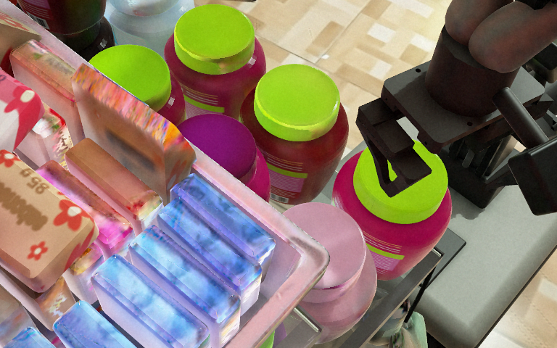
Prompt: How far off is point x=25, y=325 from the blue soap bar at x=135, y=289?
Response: In the real scene, the blue soap bar at x=135, y=289 and point x=25, y=325 are separated by 73 mm, point to point.

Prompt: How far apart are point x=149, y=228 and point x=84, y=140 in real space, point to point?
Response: Between point x=149, y=228 and point x=84, y=140, the distance is 86 mm.

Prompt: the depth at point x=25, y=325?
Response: The range from the camera to point x=25, y=325 is 391 mm.

